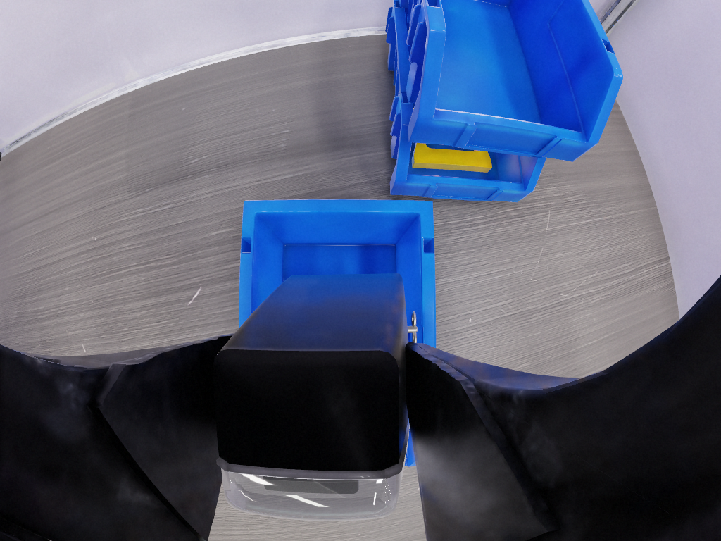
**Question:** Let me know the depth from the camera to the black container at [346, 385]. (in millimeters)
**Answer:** It's about 62 mm away.

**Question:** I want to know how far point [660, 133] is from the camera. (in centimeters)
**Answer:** Its depth is about 40.3 cm.

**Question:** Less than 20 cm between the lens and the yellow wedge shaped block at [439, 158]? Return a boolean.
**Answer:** False

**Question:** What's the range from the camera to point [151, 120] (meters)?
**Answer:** Depth: 0.392 m.

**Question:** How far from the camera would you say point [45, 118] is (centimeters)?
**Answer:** Roughly 40.4 cm from the viewpoint.

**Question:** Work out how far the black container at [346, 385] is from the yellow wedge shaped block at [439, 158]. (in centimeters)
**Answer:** roughly 36.1 cm

